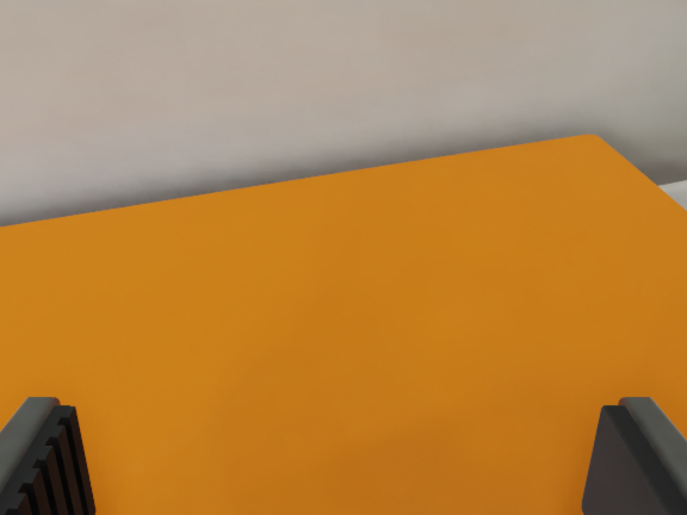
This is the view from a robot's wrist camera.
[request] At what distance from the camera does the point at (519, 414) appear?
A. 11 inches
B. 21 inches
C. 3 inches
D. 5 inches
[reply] D
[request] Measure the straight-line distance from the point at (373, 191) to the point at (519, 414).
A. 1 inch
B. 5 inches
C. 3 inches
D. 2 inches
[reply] C
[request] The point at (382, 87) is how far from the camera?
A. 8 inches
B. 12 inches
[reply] A
